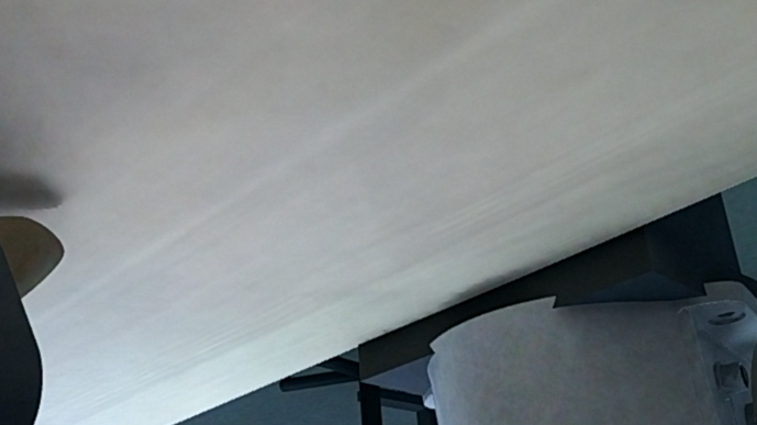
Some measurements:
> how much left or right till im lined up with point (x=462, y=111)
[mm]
19 mm to the right
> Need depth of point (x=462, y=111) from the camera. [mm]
approximately 310 mm
